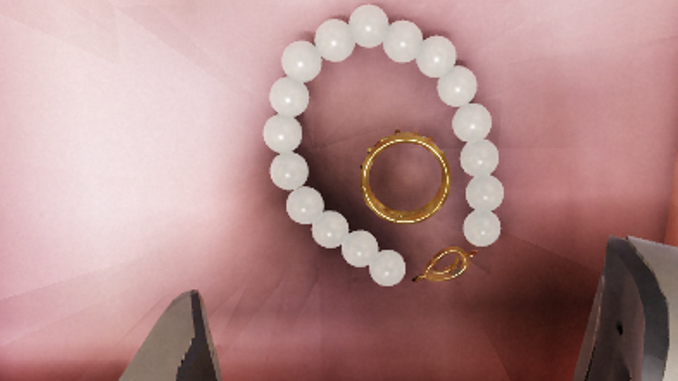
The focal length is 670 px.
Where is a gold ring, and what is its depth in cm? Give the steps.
Position in the image: (392, 216)
Opposite edges: (360, 176), (451, 176)
Size in pixels = 451 − 360 = 91 px
True size ≈ 2.3 cm
Distance = focal length × true size / size in pixels = 670 × 2.3 / 91 = 16.9 cm
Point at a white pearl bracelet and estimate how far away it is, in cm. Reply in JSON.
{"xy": [294, 173], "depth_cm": 17.1}
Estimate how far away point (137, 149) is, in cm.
18.0
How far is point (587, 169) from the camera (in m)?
0.18
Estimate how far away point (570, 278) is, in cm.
19.0
